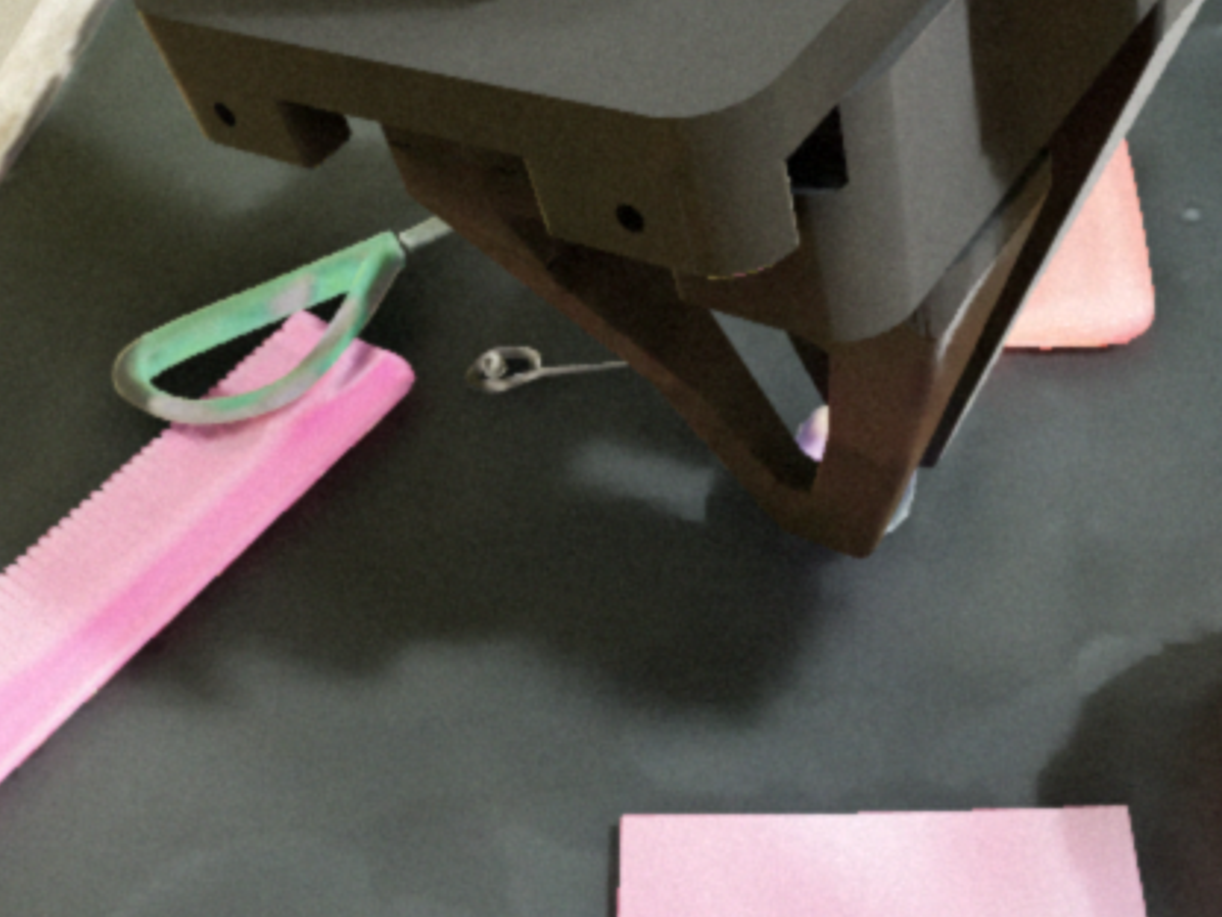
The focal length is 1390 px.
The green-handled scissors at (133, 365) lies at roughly 230 mm from the camera.
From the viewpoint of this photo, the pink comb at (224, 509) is 216 mm away.
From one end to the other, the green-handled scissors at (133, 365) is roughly 44 mm.
